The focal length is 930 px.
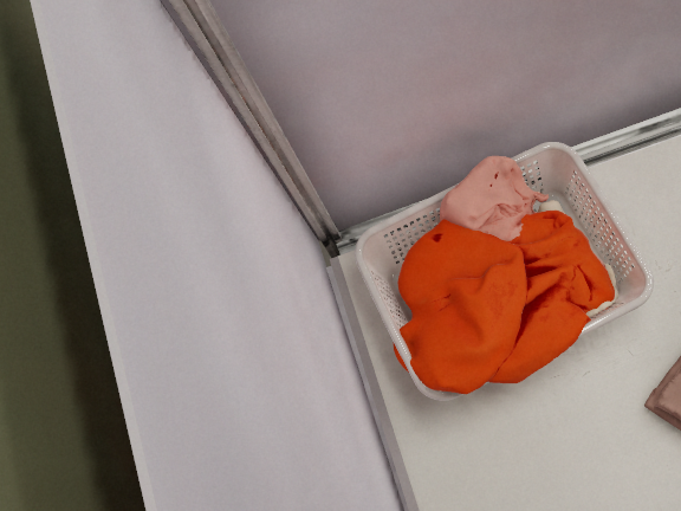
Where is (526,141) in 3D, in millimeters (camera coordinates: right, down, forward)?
(281, -172, 1390)

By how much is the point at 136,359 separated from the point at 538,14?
0.770 meters

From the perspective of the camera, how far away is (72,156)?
46.4cm

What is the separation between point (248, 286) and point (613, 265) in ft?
2.302

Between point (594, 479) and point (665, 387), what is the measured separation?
0.524 feet

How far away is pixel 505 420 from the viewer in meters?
1.306

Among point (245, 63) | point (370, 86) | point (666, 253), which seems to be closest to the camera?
point (245, 63)

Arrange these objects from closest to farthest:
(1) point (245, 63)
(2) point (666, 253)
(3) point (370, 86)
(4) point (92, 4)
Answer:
(4) point (92, 4), (1) point (245, 63), (3) point (370, 86), (2) point (666, 253)

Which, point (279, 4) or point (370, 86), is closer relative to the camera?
point (279, 4)

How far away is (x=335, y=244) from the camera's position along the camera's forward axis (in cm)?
151.7

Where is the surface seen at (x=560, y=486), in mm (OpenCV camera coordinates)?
(304, 318, 1266)

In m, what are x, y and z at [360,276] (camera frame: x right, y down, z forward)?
(0.030, 0.031, 1.408)

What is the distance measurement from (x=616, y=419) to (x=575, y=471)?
93 mm

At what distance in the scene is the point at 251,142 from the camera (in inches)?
44.23

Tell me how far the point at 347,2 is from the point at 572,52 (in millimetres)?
375

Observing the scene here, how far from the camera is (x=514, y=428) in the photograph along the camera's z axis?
1300 mm

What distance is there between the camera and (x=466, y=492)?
1287mm

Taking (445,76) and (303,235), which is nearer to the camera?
(445,76)

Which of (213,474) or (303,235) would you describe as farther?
(303,235)

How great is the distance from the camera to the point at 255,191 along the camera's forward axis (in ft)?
3.351

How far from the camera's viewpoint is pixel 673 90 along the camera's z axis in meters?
1.377

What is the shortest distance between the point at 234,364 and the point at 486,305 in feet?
2.046

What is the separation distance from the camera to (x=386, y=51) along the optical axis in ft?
3.412
